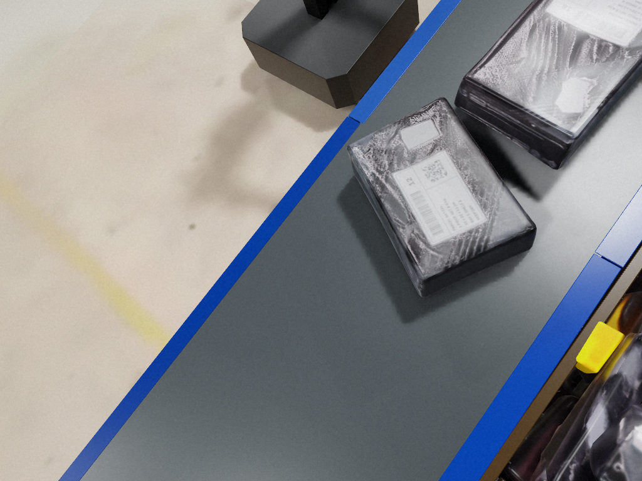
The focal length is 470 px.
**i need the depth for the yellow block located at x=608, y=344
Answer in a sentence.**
Looking through the camera, the yellow block located at x=608, y=344 is about 78.9 cm away.

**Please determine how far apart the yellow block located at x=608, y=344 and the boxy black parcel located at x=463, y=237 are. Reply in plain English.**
Straight-line distance, the yellow block located at x=608, y=344 to the boxy black parcel located at x=463, y=237: 30.6 cm.

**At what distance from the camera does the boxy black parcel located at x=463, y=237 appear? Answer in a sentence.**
Looking through the camera, the boxy black parcel located at x=463, y=237 is about 76.6 cm away.

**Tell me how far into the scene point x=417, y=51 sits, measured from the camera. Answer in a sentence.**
The estimated depth of point x=417, y=51 from the camera is 102.8 cm.

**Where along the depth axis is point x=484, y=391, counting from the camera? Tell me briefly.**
The distance from the camera to point x=484, y=391 is 78.2 cm.

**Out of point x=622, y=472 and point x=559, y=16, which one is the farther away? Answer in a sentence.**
When point x=622, y=472 and point x=559, y=16 are compared by camera distance, the farther is point x=559, y=16.

